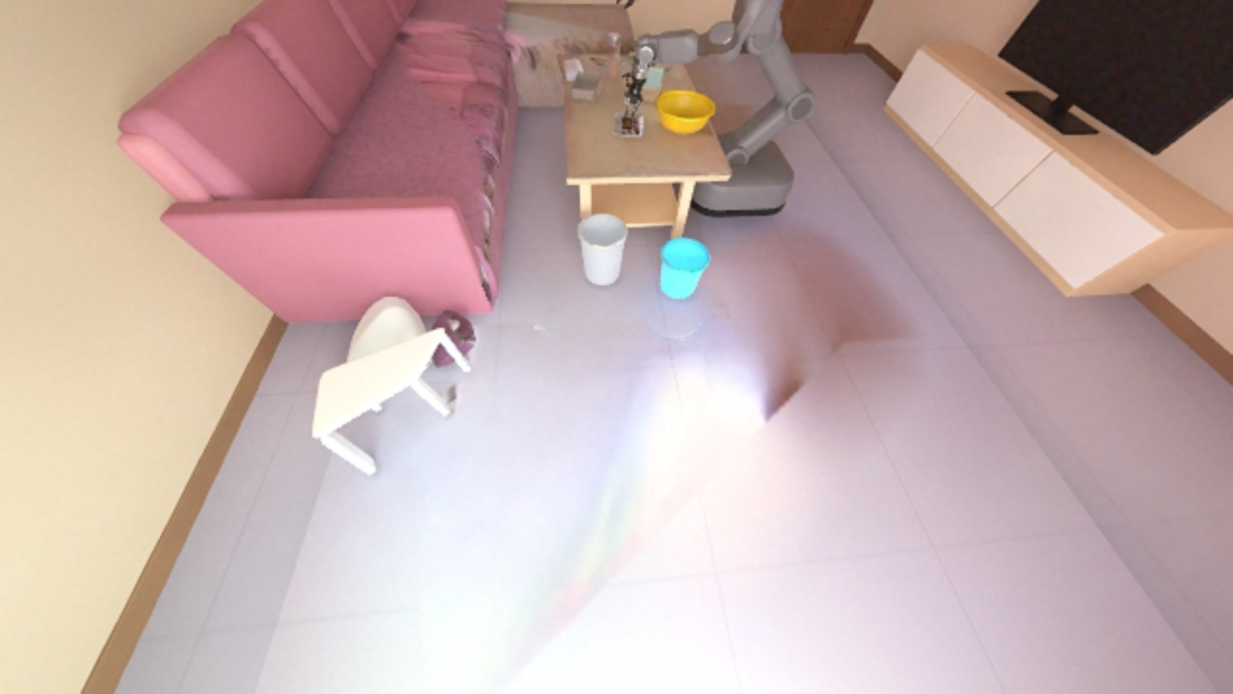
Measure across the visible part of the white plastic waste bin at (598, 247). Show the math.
Actual size: about 34.7 cm
Opposite edges: (603, 214), (603, 284)
Size in the image = 284 - 214 = 70 px
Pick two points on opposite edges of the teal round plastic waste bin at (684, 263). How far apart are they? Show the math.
Actual size: about 29.3 cm
Opposite edges: (685, 237), (685, 296)
Size in the image = 296 - 237 = 59 px
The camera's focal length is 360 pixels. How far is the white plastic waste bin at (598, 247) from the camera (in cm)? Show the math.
Depth = focal length * actual size / size in the image = 360 * 34.7 / 70 = 178.5 cm
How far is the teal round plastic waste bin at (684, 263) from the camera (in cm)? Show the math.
Depth = focal length * actual size / size in the image = 360 * 29.3 / 59 = 178.8 cm
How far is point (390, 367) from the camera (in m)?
1.26
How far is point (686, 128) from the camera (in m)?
1.74
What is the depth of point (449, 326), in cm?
160.6
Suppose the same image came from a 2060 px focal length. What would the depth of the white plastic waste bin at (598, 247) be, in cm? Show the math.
Depth = focal length * actual size / size in the image = 2060 * 34.7 / 70 = 1021.2 cm
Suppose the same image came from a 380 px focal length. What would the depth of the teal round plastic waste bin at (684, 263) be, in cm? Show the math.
Depth = focal length * actual size / size in the image = 380 * 29.3 / 59 = 188.7 cm
